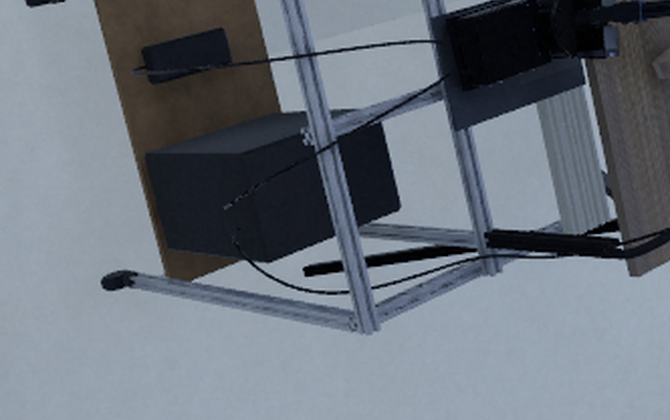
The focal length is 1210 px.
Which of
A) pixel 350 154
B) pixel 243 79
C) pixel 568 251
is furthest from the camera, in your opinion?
pixel 243 79

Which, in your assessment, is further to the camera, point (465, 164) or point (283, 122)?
point (283, 122)

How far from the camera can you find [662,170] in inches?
70.32

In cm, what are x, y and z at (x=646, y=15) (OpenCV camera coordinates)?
(38.4, -23.9, 146.8)

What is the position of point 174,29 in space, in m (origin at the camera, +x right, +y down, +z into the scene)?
(-0.256, -0.288, 1.926)

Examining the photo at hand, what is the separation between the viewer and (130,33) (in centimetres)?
188.3

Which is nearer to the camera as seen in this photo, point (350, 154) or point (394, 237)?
point (350, 154)

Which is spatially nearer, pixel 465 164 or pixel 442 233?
pixel 465 164

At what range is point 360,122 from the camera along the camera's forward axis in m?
1.491

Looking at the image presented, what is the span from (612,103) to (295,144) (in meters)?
0.457

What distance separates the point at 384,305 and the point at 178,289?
478 millimetres

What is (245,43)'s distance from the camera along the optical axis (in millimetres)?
2001

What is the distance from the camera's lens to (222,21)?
6.482ft

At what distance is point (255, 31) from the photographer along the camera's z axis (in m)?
2.011

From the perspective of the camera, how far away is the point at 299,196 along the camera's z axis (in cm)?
171.5

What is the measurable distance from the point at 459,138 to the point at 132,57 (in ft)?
1.956

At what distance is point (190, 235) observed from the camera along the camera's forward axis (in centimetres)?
185.2

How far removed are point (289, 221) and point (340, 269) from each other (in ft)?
1.883

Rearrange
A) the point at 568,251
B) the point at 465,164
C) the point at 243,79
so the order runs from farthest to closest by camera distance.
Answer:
the point at 243,79
the point at 465,164
the point at 568,251

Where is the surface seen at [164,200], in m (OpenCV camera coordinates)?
(-0.263, -0.015, 1.889)

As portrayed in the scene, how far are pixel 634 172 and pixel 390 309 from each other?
46.3 cm

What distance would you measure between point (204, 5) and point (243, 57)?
0.358 feet

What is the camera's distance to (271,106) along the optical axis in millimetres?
2035
